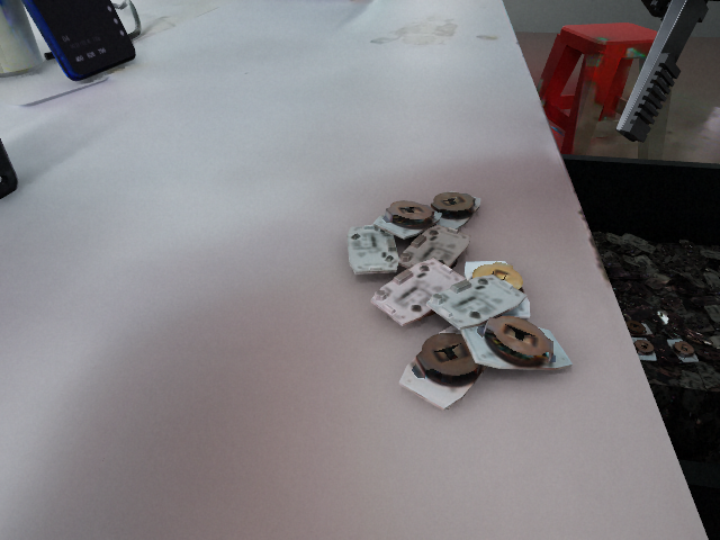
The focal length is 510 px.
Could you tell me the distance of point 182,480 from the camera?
0.393ft

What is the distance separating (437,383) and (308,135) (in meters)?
0.196

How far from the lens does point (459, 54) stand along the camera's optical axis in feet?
1.465

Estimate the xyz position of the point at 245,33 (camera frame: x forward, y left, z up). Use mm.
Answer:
(523, 118, 244)

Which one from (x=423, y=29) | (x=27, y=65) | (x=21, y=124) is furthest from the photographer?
(x=423, y=29)

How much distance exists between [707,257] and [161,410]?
2.231 feet

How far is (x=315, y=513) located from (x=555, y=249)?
136mm

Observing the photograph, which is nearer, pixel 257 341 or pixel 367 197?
pixel 257 341

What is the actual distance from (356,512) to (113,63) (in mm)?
415

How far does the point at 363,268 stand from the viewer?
17.9cm

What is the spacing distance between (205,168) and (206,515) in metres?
0.187

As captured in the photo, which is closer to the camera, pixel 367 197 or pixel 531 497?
pixel 531 497

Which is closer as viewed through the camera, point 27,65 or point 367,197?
point 367,197

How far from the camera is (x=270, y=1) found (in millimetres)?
685

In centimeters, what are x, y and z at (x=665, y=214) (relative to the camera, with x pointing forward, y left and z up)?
(67.0, -40.4, 7.4)

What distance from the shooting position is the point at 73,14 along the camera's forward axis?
377 millimetres

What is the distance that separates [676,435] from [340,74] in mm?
439

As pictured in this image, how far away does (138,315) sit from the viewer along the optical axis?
0.550 ft

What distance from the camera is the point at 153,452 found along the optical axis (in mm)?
126

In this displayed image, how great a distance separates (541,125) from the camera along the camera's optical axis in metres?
0.306

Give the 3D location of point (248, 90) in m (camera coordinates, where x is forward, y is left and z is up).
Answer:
(0.365, 0.081, 0.129)

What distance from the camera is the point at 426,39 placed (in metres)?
0.494

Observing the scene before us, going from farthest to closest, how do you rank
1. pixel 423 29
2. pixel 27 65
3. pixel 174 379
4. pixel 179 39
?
pixel 423 29
pixel 179 39
pixel 27 65
pixel 174 379
